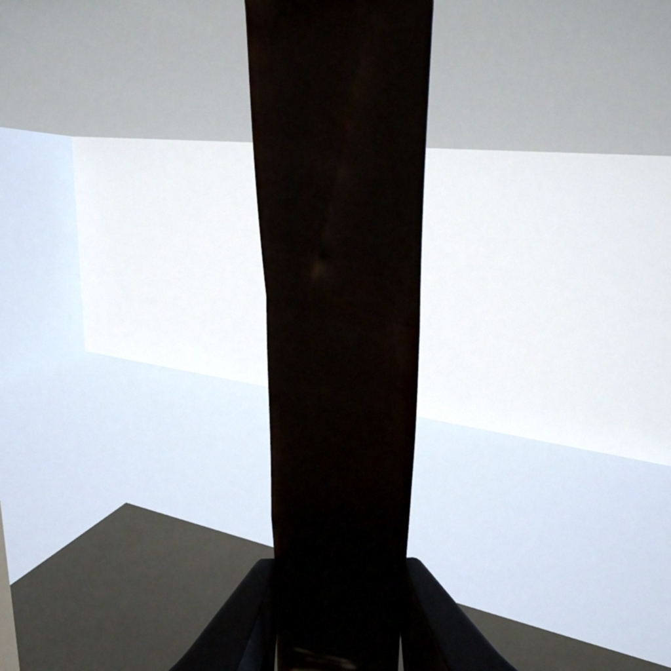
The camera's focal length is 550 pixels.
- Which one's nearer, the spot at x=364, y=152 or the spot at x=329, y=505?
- the spot at x=364, y=152
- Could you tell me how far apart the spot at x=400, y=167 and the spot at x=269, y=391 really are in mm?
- 39 mm
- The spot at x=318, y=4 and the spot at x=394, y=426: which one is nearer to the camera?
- the spot at x=318, y=4
